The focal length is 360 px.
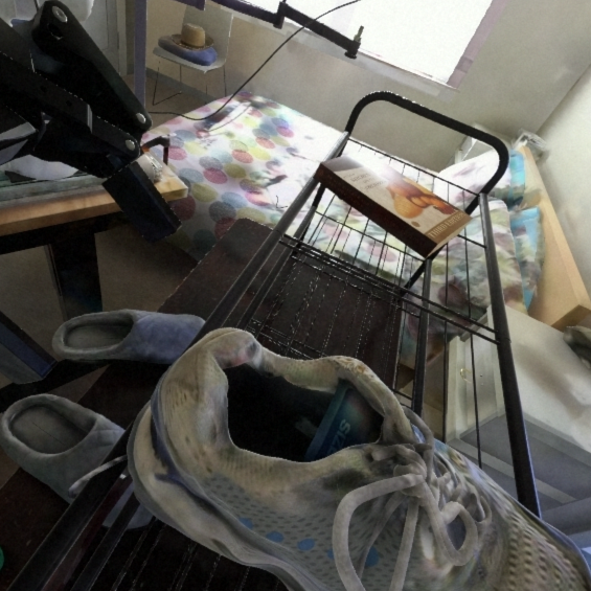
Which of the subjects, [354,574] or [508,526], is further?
[508,526]

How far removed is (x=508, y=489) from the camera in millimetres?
1149

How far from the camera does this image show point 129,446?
20.2 cm

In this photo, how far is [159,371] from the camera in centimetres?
59.3

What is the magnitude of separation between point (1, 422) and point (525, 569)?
56.2 cm

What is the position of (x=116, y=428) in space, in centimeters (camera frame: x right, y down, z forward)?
(-23.3, 17.0, 44.3)

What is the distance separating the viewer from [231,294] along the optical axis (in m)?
0.33

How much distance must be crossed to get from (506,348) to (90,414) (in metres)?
0.51

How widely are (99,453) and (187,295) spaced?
14.43 inches

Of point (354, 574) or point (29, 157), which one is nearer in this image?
point (354, 574)

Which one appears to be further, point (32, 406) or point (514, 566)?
point (32, 406)

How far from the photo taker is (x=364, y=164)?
0.56 metres

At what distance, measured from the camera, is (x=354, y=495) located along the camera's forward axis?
0.12 m

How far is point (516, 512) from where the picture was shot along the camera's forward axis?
0.708 feet

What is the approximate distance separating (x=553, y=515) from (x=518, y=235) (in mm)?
1095

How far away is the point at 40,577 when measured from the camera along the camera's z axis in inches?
6.50

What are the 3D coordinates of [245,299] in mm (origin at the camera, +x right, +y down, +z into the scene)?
(-115, 7, 768)
